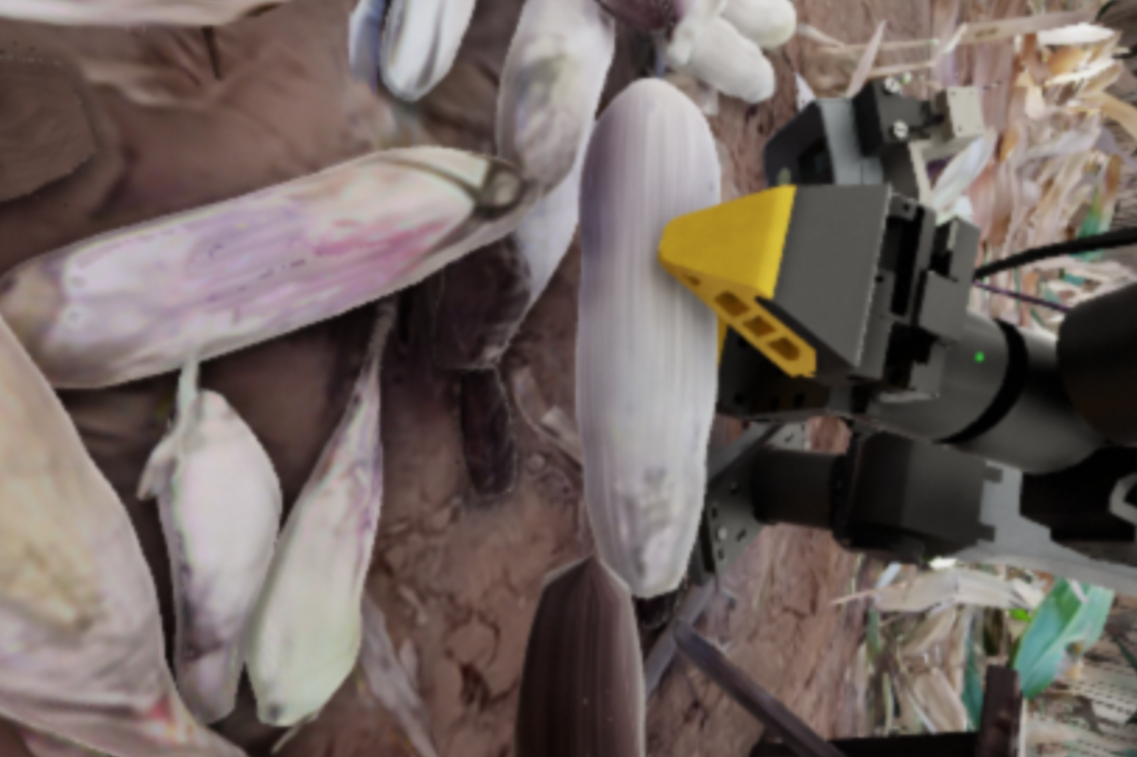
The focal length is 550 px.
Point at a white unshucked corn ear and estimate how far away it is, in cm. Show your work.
Position in the image: (660, 364)
Endpoints: (643, 597), (651, 78)
Apparent size = √((651 - 643)² + (597 - 78)²) = 519 px
Physical size ≈ 18.1 cm
Distance = focal length · physical size / apparent size = 550 · 18.1 / 519 = 19.2 cm
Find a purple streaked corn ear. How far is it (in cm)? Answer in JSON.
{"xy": [339, 213], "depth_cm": 22.5}
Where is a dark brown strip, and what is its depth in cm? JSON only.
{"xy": [596, 666], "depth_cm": 6.3}
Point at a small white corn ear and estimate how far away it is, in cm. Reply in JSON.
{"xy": [202, 462], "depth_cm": 21.0}
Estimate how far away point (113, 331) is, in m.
0.190
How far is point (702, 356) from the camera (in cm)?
18.9
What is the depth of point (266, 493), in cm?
22.9
